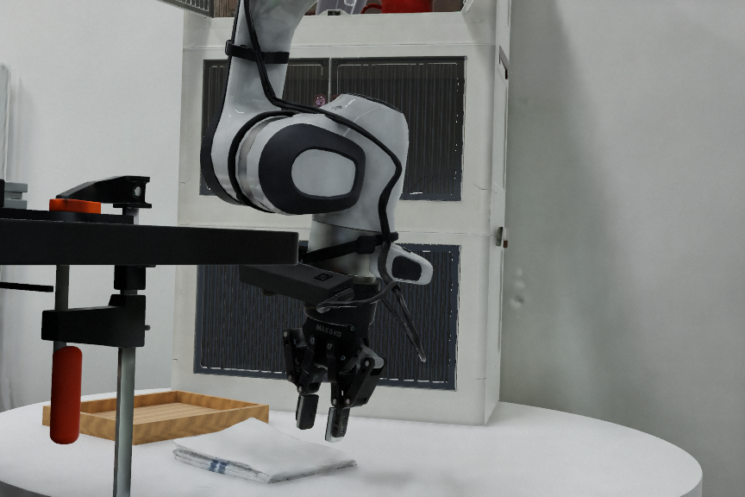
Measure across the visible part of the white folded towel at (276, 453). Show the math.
Actual size ≈ 17.1 cm
Edge pixels: (196, 436), (340, 468)
Size in pixels = √((340 - 196)² + (468 - 436)²) = 148 px
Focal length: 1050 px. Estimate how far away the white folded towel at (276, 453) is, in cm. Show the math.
Depth = focal length × actual size / size in pixels = 1050 × 17.1 / 148 = 121.3 cm
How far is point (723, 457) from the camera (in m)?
1.678
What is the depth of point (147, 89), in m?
1.965
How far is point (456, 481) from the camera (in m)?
1.122
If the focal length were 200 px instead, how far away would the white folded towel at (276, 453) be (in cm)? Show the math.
Depth = focal length × actual size / size in pixels = 200 × 17.1 / 148 = 23.1 cm
